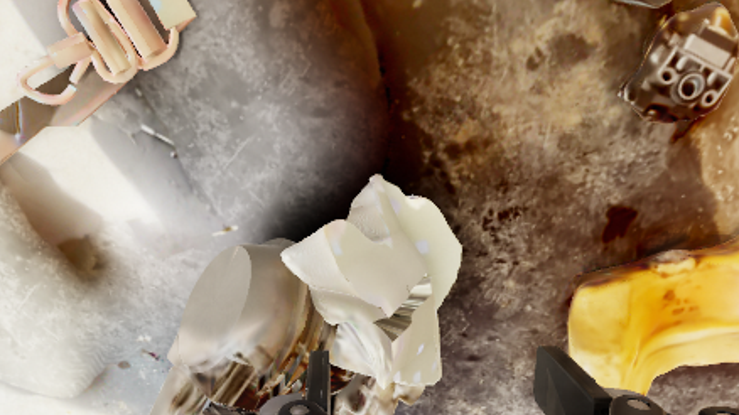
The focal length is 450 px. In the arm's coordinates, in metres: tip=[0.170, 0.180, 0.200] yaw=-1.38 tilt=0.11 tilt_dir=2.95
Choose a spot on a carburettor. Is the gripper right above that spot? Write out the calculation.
Carburettor: pixel (706, 51)
Where the gripper would land: (397, 242)
Gap right in the image ≈ 0.203 m
Gap up in the image ≈ 0.123 m
Image right, in the arm's axes = (cos(yaw), sin(yaw)) = (cos(-1.38), sin(-1.38)) = (0.190, -0.982)
Image up, in the arm's axes = (-sin(yaw), cos(yaw)) = (0.982, 0.190)
Move = gap right × image right + gap up × image up = 0.203 × (0.190, -0.982) + 0.123 × (0.982, 0.190) = (0.159, -0.176) m
Target = tip + move = (0.170, 0.180) + (0.159, -0.176) = (0.329, 0.004) m
Length of the move = √(0.159² + (-0.176)²) = 0.237 m
Lined up (within 0.02 m)? 0.237 ≥ 0.02, so no
